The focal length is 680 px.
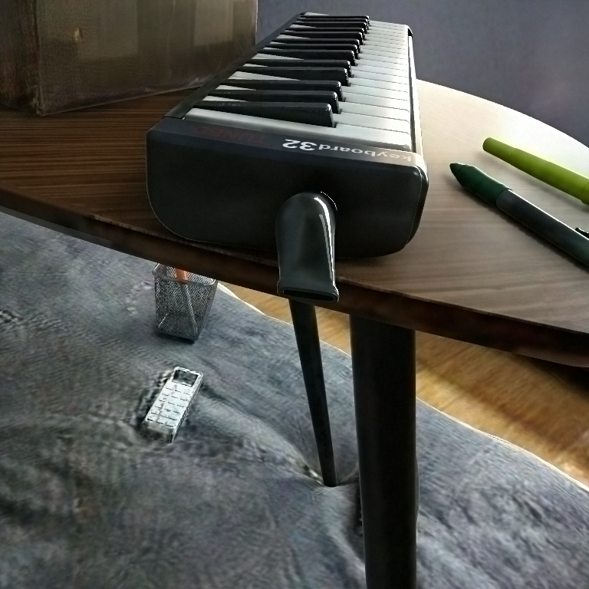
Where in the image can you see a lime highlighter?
(565,175)

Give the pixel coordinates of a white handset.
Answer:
[191, 381]

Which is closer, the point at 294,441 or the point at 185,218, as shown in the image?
the point at 185,218

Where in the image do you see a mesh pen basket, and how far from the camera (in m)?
(164,324), 1.112 m

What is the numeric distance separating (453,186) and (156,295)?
31.41 inches

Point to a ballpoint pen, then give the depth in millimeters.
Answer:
(478,184), 317 millimeters

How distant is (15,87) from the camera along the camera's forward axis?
383 mm

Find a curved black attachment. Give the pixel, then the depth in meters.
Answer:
[314, 231], 0.187 meters

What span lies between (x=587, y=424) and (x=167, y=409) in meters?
1.22

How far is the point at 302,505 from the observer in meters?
0.78

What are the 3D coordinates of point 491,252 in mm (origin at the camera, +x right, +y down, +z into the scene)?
(78, -17, 268)

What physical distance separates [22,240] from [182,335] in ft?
1.54

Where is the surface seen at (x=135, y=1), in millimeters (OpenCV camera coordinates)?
(-95, -175, 405)

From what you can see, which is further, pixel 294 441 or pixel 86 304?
pixel 86 304

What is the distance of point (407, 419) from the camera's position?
0.33 meters

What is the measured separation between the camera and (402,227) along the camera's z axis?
9.22 inches

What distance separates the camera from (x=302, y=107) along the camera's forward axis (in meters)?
0.26

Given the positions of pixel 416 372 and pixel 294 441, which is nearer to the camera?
pixel 294 441

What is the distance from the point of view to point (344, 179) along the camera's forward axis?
230mm

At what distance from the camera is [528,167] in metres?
0.35

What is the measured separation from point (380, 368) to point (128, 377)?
0.70 m

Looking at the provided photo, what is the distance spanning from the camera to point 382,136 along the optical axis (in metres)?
0.25
